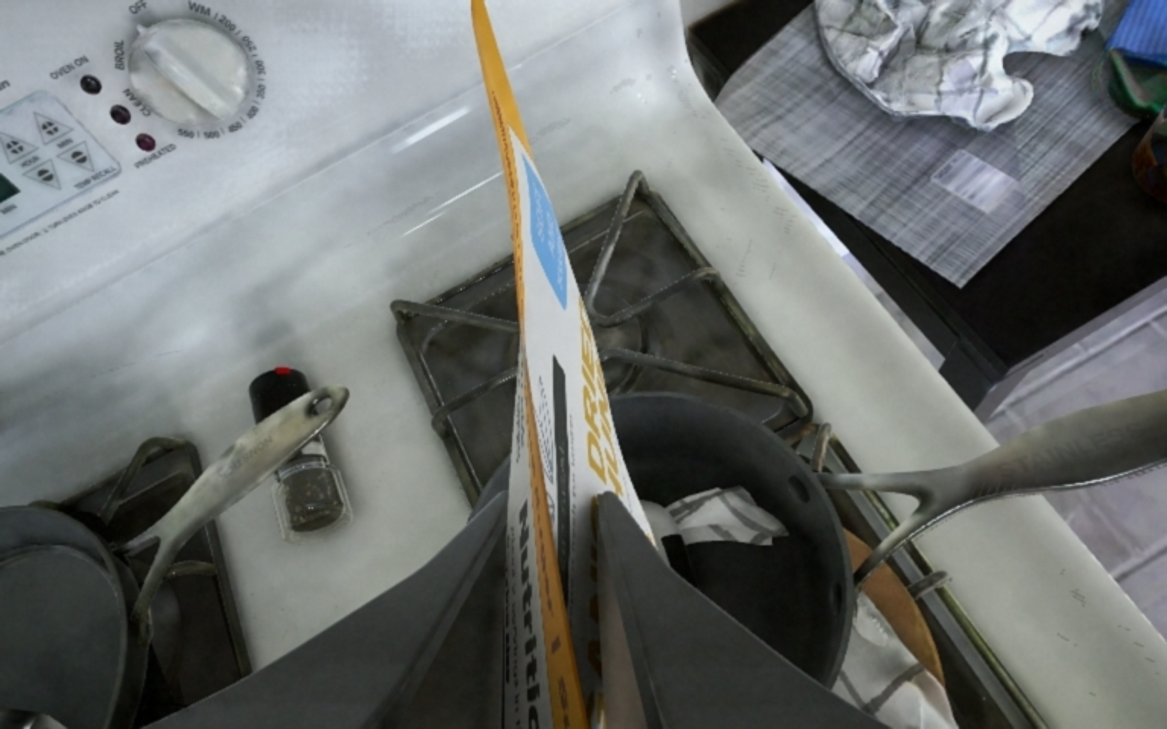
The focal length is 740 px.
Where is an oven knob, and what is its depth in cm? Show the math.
Position in the image: (187, 55)
Edges: (189, 20), (189, 124)
Apparent size = 124 − 20 = 104 px
Actual size ≈ 5.2 cm
Distance from the camera = focal length × actual size / apparent size = 740 × 5.2 / 104 = 37.0 cm
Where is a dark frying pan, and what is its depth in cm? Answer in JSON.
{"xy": [242, 470], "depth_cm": 39.2}
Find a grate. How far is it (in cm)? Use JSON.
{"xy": [707, 271], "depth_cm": 48.0}
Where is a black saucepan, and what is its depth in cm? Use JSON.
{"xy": [678, 462], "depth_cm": 40.4}
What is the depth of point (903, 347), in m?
0.453
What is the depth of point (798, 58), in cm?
78.1
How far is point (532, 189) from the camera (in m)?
0.113
